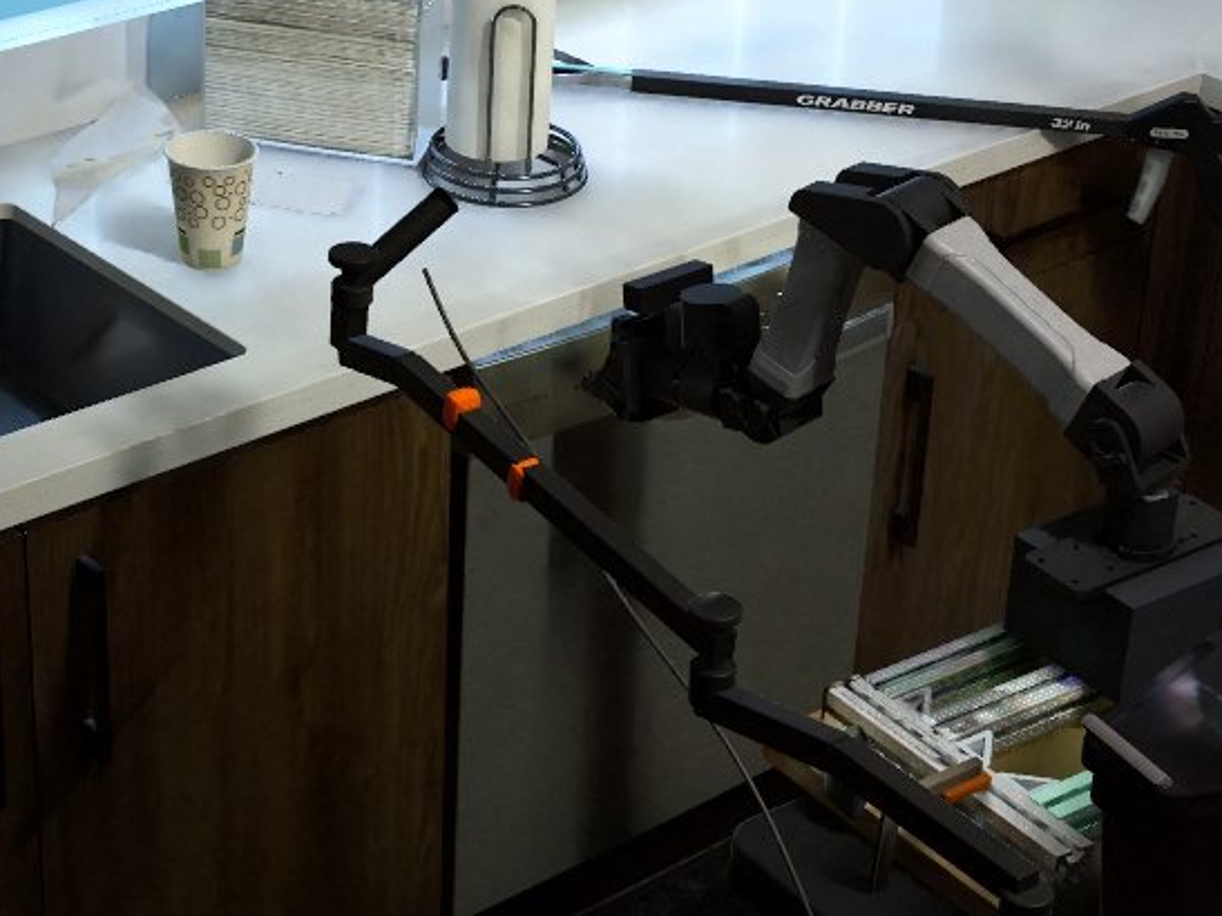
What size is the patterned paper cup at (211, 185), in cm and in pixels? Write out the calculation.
True size ≈ 13.5 cm
Endpoints: (211, 129), (211, 270)
Size in the image = 270 - 129 = 141 px
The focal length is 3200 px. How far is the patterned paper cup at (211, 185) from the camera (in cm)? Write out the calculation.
Distance = focal length · true size / size in the image = 3200 · 13.5 / 141 = 306.4 cm
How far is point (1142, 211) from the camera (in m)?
3.519
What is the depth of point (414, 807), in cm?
320.8
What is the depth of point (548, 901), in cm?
356.8
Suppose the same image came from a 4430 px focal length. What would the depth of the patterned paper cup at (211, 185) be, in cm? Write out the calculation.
Distance = focal length · true size / size in the image = 4430 · 13.5 / 141 = 424.1 cm
